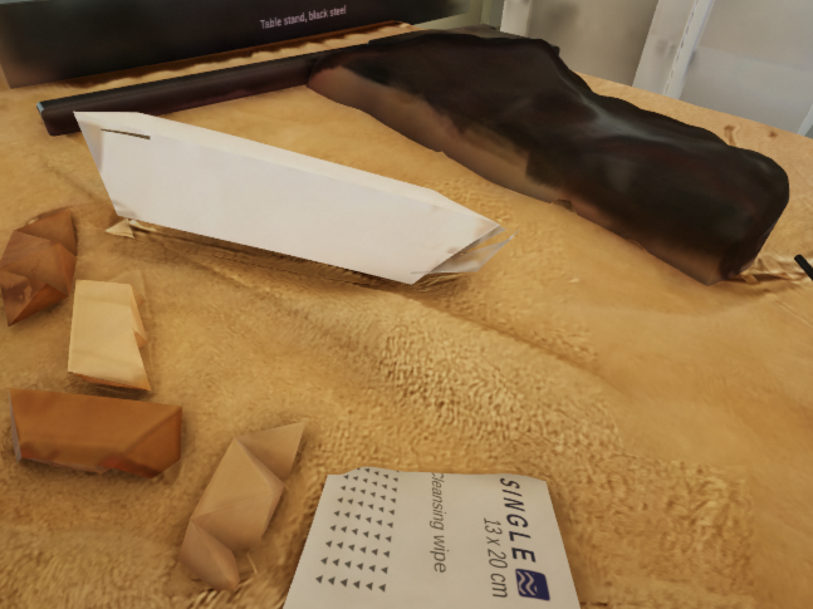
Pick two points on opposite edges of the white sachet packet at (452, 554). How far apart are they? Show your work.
Actual size ≈ 7.9 cm
Edge pixels: (304, 547), (567, 560)
Apparent size = √((567 - 304)² + (560 - 547)²) = 263 px
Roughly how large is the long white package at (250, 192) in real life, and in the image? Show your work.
Actual size ≈ 19.2 cm
Edge pixels: (91, 155), (498, 251)
Apparent size = √((498 - 91)² + (251 - 155)²) = 418 px
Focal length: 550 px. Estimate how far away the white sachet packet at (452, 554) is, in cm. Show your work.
Depth = focal length · actual size / apparent size = 550 · 7.9 / 263 = 16.5 cm
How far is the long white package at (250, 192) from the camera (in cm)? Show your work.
Depth = focal length · actual size / apparent size = 550 · 19.2 / 418 = 25.3 cm
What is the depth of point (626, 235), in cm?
32.8
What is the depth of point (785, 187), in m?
0.286
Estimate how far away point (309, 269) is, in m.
0.292
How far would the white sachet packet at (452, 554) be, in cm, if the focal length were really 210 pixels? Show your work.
Depth = focal length · actual size / apparent size = 210 · 7.9 / 263 = 6.3 cm
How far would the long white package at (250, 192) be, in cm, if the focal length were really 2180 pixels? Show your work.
Depth = focal length · actual size / apparent size = 2180 · 19.2 / 418 = 100.1 cm
